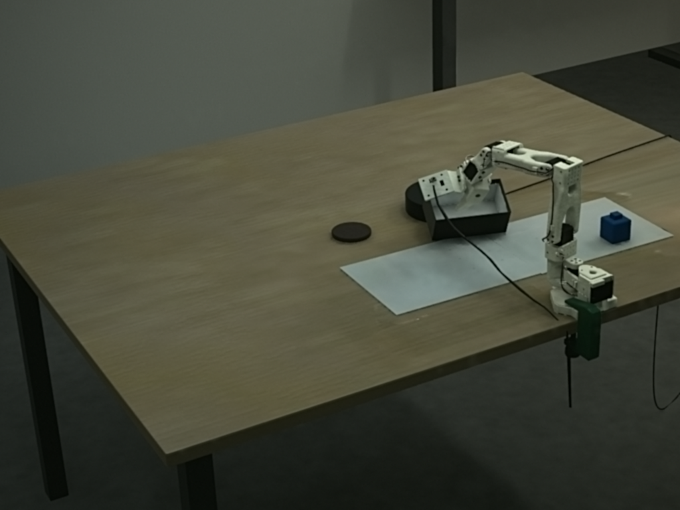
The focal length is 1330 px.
At what distance from the camera does the blue block at column 614, row 221 appear?
A) 9.90 metres B) 2.47 metres C) 4.94 metres D) 1.23 metres
B) 2.47 metres
Length of the straight line joining the white paper sheet at column 416, row 277 and the blue block at column 614, row 221?
A) 0.16 metres B) 0.39 metres C) 0.62 metres D) 0.25 metres
B) 0.39 metres
how far away is the white paper sheet at column 416, row 277 from the camera in this shot
A) 2.39 metres B) 1.26 metres C) 4.53 metres D) 0.66 metres
A) 2.39 metres
Compared with pixel column 234, row 208, is pixel column 560, row 196 closer to the camera?
A) Yes B) No
A) Yes
Given pixel column 206, row 397 and pixel column 124, row 188, return the one closer to the camera.
A) pixel column 124, row 188 B) pixel column 206, row 397
B) pixel column 206, row 397
Estimate depth: pixel column 474, row 257.
A) 0.66 metres B) 2.45 metres C) 1.27 metres
B) 2.45 metres
Can you tell how far pixel column 404, row 364 is from the camera?
A) 1.07 metres B) 2.98 metres C) 1.51 metres D) 2.12 metres
D) 2.12 metres
distance from camera to pixel column 572, row 171?
A) 1.24 metres B) 2.19 metres
B) 2.19 metres
